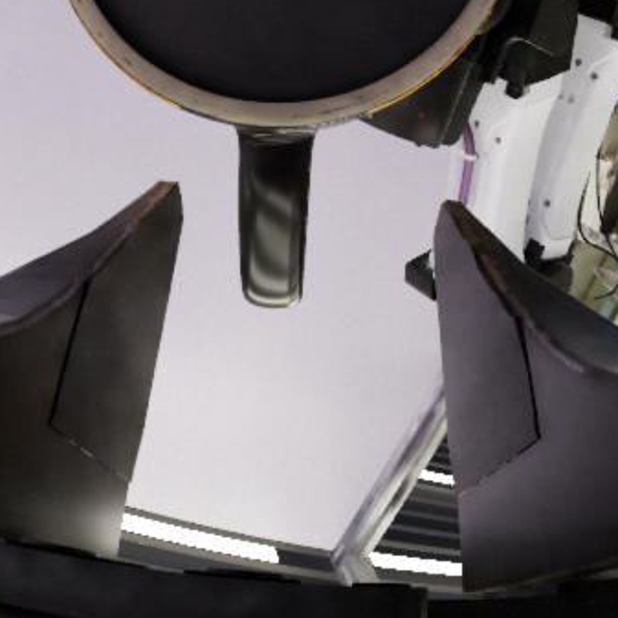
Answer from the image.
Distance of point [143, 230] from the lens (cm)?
Roughly 12 cm.
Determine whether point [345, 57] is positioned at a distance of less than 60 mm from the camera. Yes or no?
No
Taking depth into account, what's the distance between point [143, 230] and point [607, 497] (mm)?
My estimate is 85 mm.
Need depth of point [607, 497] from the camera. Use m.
I'd say 0.06 m.
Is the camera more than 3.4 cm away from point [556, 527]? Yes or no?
Yes
